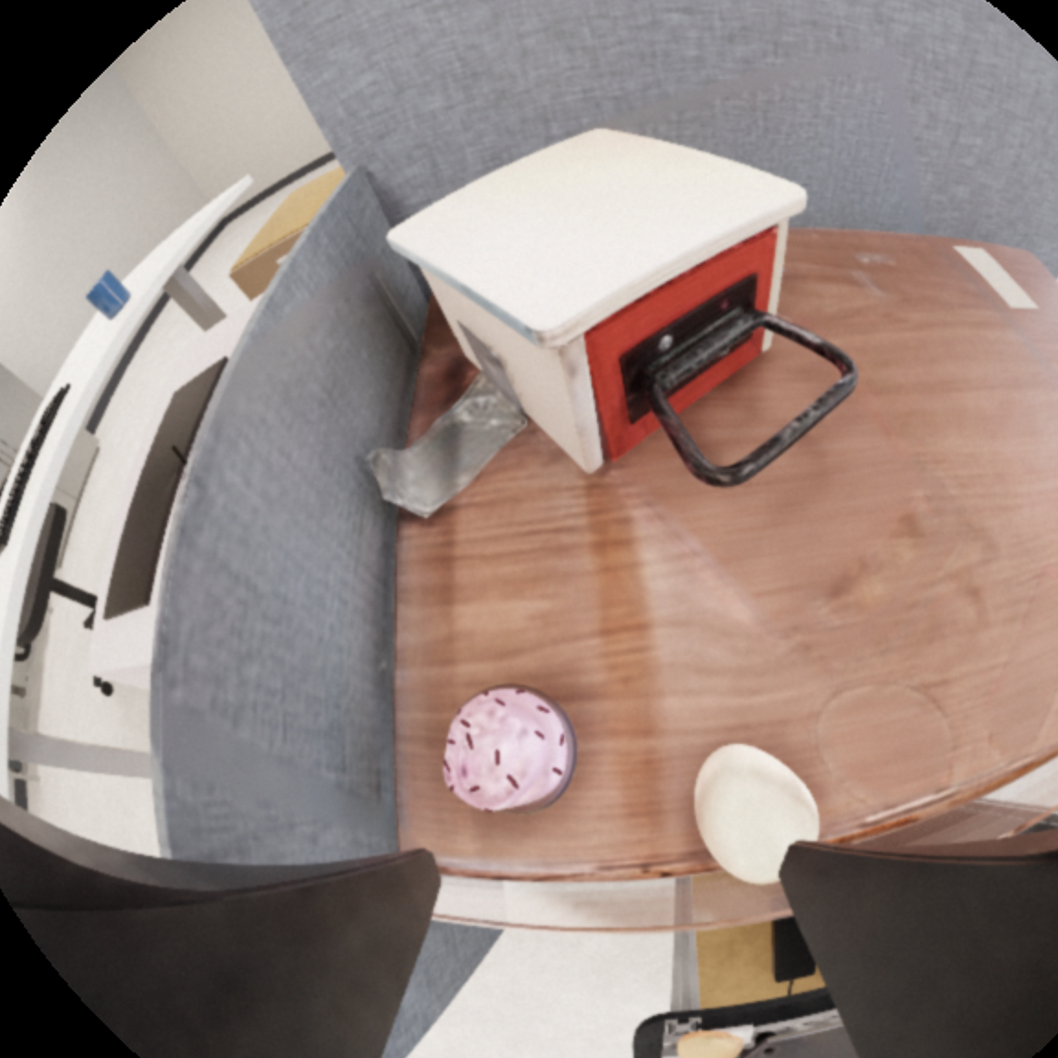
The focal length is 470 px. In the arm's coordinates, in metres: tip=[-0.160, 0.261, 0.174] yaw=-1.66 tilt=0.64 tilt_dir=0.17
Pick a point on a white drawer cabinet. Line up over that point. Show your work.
White drawer cabinet: at (517, 292)
Where the gripper would land: (643, 803)
Error right in the picture ≈ -0.029 m
Error up in the picture ≈ 0.164 m
Picture right, in the arm's axes = (cos(yaw), sin(yaw)) = (cos(-1.66), sin(-1.66)) = (-0.089, -0.996)
Picture up, in the arm's axes = (-sin(yaw), cos(yaw)) = (0.996, -0.089)
Move = error right · picture right + error up · picture up = -0.029 · (-0.089, -0.996) + 0.164 · (0.996, -0.089) = (0.166, 0.014) m
Goal = tip + move = (-0.160, 0.261) + (0.166, 0.014) = (0.006, 0.275) m
Distance to move = √(0.166² + 0.014²) = 0.167 m
Lined up before moving (within 0.02 m)? 0.167 ≥ 0.02, so no
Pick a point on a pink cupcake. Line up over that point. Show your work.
Pink cupcake: at (517, 737)
Where the gripper would land: (643, 803)
Error right in the picture ≈ -0.037 m
Error up in the picture ≈ 0.028 m
Picture right, in the arm's axes = (cos(yaw), sin(yaw)) = (cos(-1.66), sin(-1.66)) = (-0.089, -0.996)
Picture up, in the arm's axes = (-sin(yaw), cos(yaw)) = (0.996, -0.089)
Move = error right · picture right + error up · picture up = -0.037 · (-0.089, -0.996) + 0.028 · (0.996, -0.089) = (0.031, 0.034) m
Goal = tip + move = (-0.160, 0.261) + (0.031, 0.034) = (-0.129, 0.295) m
Distance to move = √(0.031² + 0.034²) = 0.046 m
Lined up before moving (within 0.02 m)? 0.046 ≥ 0.02, so no
